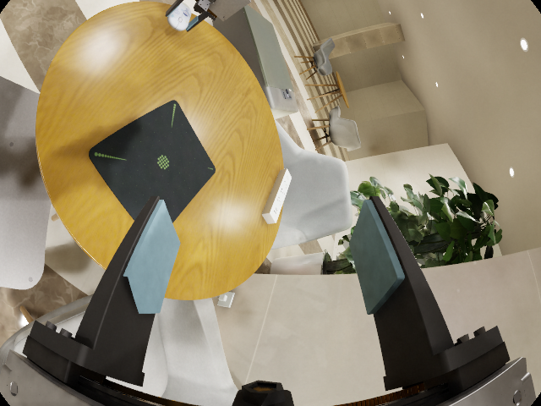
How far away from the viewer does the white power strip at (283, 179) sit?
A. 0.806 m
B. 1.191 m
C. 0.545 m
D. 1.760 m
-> A
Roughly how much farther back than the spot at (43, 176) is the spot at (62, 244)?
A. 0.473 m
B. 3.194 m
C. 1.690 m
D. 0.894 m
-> A
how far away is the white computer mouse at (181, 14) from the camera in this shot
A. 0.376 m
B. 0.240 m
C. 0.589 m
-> A
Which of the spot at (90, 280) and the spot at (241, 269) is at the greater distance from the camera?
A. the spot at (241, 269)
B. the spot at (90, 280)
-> B
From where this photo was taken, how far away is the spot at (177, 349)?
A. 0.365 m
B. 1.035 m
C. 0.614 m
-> C
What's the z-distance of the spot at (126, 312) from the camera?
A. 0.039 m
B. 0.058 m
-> B
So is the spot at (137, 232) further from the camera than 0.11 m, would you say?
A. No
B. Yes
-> A
